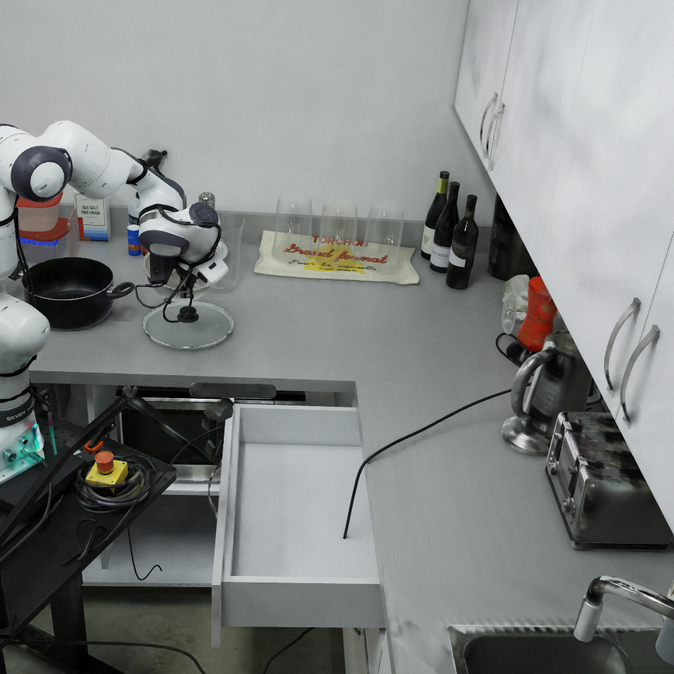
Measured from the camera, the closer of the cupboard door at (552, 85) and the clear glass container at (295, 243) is the cupboard door.
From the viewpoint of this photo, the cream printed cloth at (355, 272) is 2.81 m away.
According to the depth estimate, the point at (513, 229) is 2.78 m from the camera.
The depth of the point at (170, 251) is 2.00 m.
